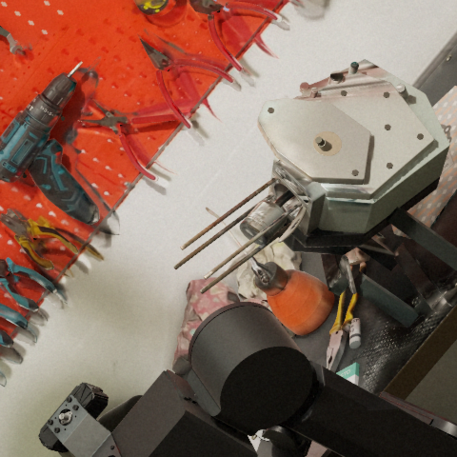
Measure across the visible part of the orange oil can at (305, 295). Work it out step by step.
Actual size: about 8.9 cm
Endpoints: (283, 324), (318, 279)
Size in the image = sqrt((318 - 283)^2 + (324 - 279)^2) = 57 px
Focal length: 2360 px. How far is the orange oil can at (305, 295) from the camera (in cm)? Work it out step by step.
Depth = focal length * actual size / size in the image = 2360 * 8.9 / 57 = 368.5 cm
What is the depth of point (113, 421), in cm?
381.1
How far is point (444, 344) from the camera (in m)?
3.43
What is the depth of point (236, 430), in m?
2.82
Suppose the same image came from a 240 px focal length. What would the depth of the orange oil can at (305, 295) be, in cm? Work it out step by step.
Depth = focal length * actual size / size in the image = 240 * 8.9 / 57 = 37.5 cm
